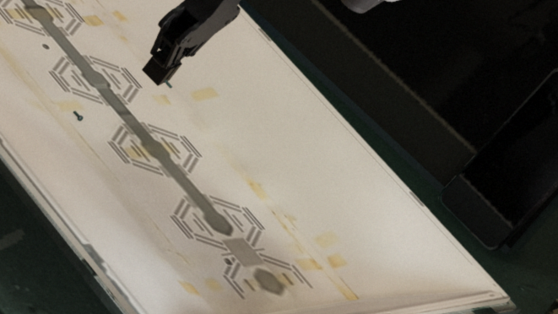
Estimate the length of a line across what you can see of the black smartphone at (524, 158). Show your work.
Actual size: about 7.3 cm
Edge pixels: (496, 132), (557, 188)
Apparent size = sqrt((557 - 496)^2 + (188 - 132)^2) = 83 px
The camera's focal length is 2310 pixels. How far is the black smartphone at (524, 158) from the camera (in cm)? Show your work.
Distance from the camera = focal length * actual size / apparent size = 2310 * 7.3 / 83 = 203.2 cm
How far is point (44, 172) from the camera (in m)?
1.668
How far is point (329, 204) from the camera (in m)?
1.863
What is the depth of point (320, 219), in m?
1.848
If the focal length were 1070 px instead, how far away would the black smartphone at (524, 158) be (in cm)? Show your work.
Distance from the camera = focal length * actual size / apparent size = 1070 * 7.3 / 83 = 94.1 cm
